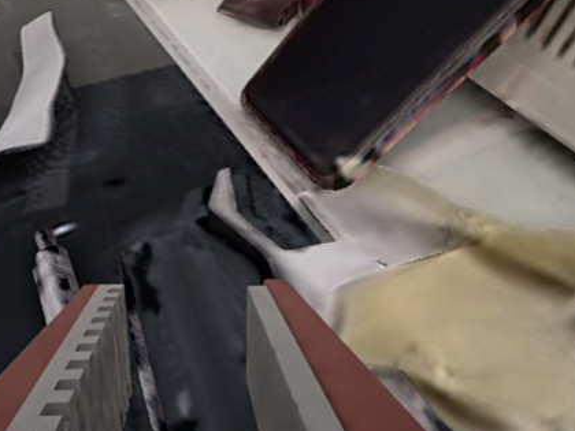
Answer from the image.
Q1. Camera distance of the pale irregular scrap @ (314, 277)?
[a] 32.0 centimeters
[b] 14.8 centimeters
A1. b

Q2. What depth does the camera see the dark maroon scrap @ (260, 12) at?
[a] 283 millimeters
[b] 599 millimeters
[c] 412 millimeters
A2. a

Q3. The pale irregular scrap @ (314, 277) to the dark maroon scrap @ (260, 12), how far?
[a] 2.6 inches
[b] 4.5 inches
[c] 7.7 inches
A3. c

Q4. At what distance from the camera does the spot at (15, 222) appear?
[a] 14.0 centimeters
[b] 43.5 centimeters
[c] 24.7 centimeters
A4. a

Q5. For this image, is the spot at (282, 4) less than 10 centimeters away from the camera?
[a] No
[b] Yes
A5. a

